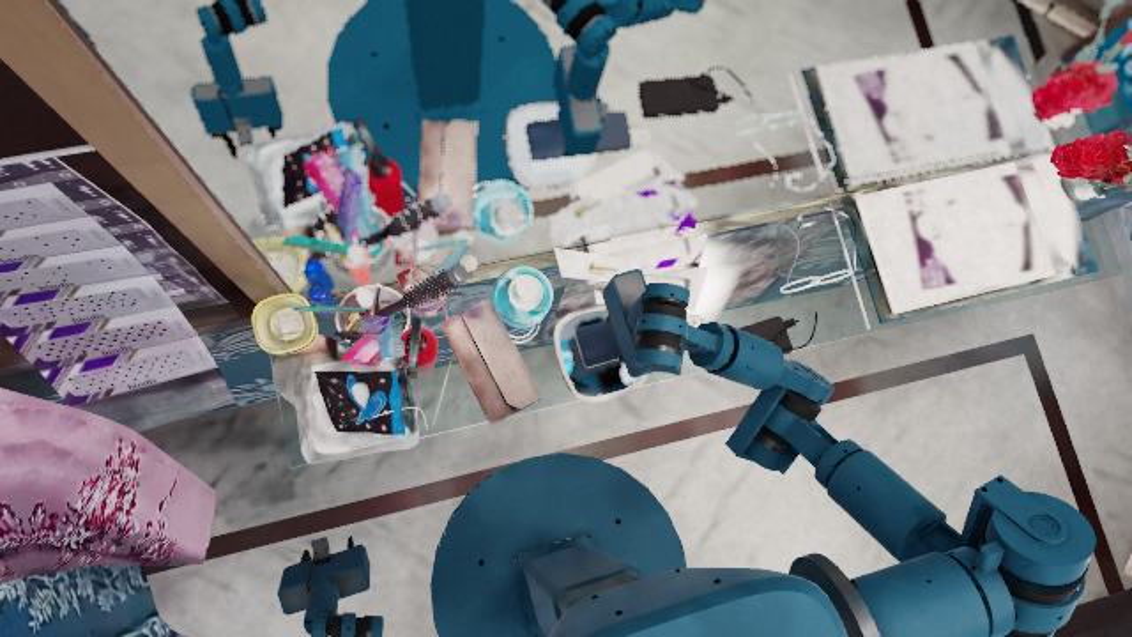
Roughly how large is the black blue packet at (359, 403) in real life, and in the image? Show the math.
Physical span ≈ 11.2 cm
Edge pixels: (325, 403), (401, 403)
Span in pixels = 401 − 325 = 76 px
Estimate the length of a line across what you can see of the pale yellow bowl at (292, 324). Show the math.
Physical span ≈ 8.7 cm
Edge pixels: (254, 330), (312, 316)
Span in pixels = √((312 − 254)² + (330 − 316)²) = 60 px
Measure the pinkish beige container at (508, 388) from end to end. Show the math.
Physical span ≈ 18.3 cm
Edge pixels: (463, 309), (516, 412)
Span in pixels = √((516 − 463)² + (412 − 309)²) = 116 px
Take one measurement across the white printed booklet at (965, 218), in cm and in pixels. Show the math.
Physical span ≈ 23.3 cm
Edge pixels: (954, 171), (985, 298)
Span in pixels = √((985 − 954)² + (298 − 171)²) = 131 px
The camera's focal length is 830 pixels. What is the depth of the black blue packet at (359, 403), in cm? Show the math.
Distance from the camera = focal length × physical span ÷ span in pixels = 830 × 11.2 ÷ 76 = 122.3 cm
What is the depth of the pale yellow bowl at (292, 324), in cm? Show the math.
Distance from the camera = focal length × physical span ÷ span in pixels = 830 × 8.7 ÷ 60 = 120.3 cm
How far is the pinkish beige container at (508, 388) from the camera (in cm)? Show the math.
Distance from the camera = focal length × physical span ÷ span in pixels = 830 × 18.3 ÷ 116 = 130.9 cm
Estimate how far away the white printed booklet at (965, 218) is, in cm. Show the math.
Distance from the camera = focal length × physical span ÷ span in pixels = 830 × 23.3 ÷ 131 = 147.6 cm
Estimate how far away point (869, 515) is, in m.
1.03
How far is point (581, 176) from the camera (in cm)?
106.2
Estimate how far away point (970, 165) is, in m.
1.51
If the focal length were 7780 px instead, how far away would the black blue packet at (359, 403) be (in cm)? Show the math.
Distance from the camera = focal length × physical span ÷ span in pixels = 7780 × 11.2 ÷ 76 = 1146.5 cm
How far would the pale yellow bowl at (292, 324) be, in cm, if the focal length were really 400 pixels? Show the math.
Distance from the camera = focal length × physical span ÷ span in pixels = 400 × 8.7 ÷ 60 = 58.0 cm
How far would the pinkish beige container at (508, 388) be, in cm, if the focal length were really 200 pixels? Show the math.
Distance from the camera = focal length × physical span ÷ span in pixels = 200 × 18.3 ÷ 116 = 31.6 cm
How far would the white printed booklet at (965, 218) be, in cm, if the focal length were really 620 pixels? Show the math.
Distance from the camera = focal length × physical span ÷ span in pixels = 620 × 23.3 ÷ 131 = 110.3 cm
